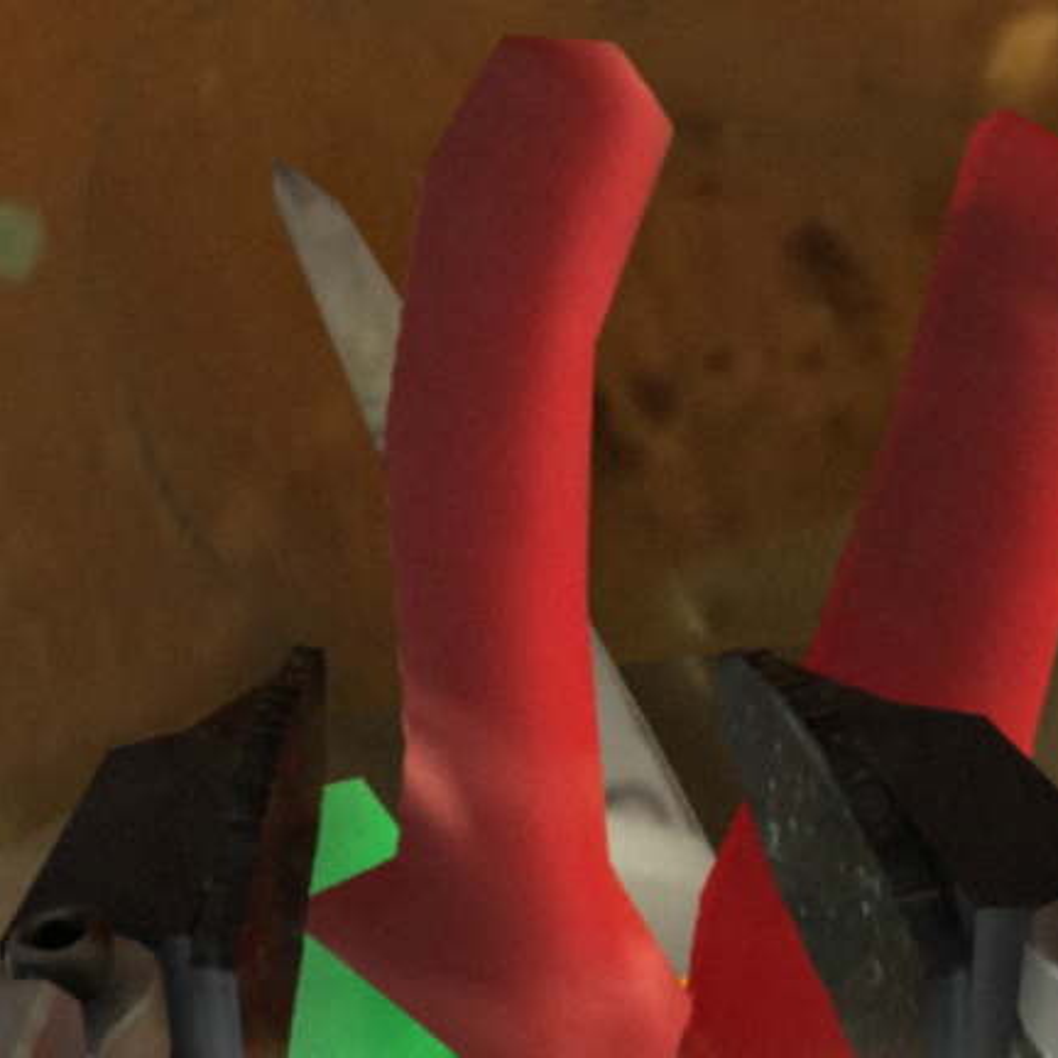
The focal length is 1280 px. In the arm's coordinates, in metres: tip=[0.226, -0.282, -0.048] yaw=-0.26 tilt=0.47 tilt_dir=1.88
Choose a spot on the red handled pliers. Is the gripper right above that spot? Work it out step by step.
Red handled pliers: at (510, 900)
Spot straight below the gripper: (555, 680)
Error right in the image ≈ -0.007 m
Error up in the image ≈ -0.026 m
Image right, in the arm's axes = (cos(yaw), sin(yaw)) = (cos(-0.26), sin(-0.26)) = (0.966, -0.257)
Image up, in the arm's axes = (-sin(yaw), cos(yaw)) = (0.257, 0.966)
Move = error right * image right + error up * image up = -0.007 * (0.966, -0.257) + (-0.026) * (0.257, 0.966) = (-0.013, -0.023) m
Goal = tip + move = (0.226, -0.282) + (-0.013, -0.023) = (0.213, -0.305) m
Distance to move = sqrt((-0.013)^2 + (-0.023)^2) = 0.026 m
Lined up (within 0.02 m)? 0.026 >= 0.02, so no
